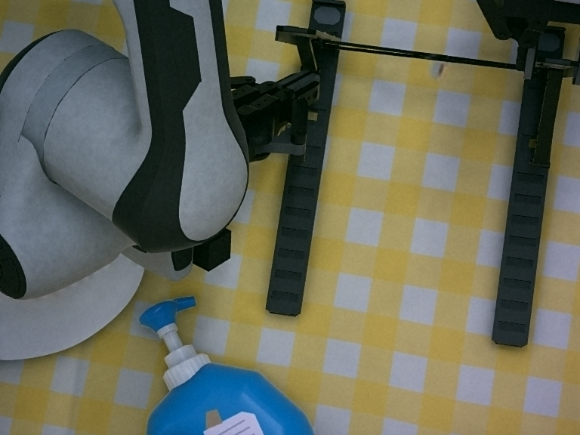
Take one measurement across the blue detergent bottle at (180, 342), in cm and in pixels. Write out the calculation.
Physical span ≈ 6.4 cm
Opposite edges: (162, 301), (194, 373)
Apparent span = sqrt((194 - 162)^2 + (373 - 301)^2) = 79 px
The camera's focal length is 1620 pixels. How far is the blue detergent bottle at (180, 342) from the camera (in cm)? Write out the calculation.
Depth = focal length * physical span / apparent span = 1620 * 6.4 / 79 = 131.2 cm
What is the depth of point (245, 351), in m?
1.32
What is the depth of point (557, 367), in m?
1.30
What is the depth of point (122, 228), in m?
1.03
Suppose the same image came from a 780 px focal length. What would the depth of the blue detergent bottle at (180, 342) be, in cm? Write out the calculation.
Depth = focal length * physical span / apparent span = 780 * 6.4 / 79 = 63.2 cm
